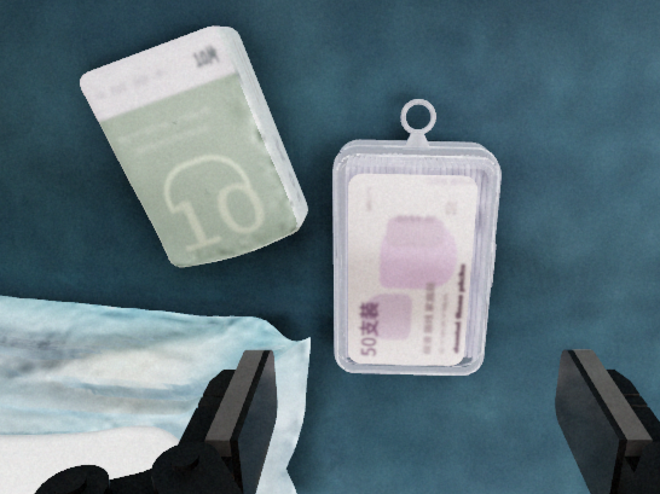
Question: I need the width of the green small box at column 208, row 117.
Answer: 52 mm

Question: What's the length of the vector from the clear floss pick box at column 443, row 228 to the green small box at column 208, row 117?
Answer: 86 mm

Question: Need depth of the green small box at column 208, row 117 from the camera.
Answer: 183 mm

